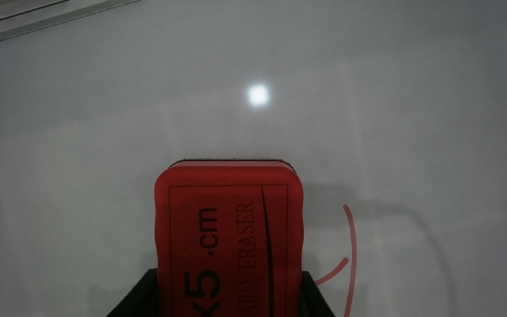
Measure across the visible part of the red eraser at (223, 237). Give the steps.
Actual span: about 5.6 cm
Edges: (154, 237), (303, 237)
Span in pixels = 303 - 154 = 149 px
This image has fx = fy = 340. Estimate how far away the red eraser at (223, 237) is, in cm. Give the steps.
Distance from the camera = focal length * actual span / span in pixels = 340 * 5.6 / 149 = 12.8 cm
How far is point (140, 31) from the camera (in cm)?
19.6
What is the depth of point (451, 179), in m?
0.206
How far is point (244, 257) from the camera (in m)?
0.128
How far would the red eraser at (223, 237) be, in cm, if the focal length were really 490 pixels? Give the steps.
Distance from the camera = focal length * actual span / span in pixels = 490 * 5.6 / 149 = 18.4 cm
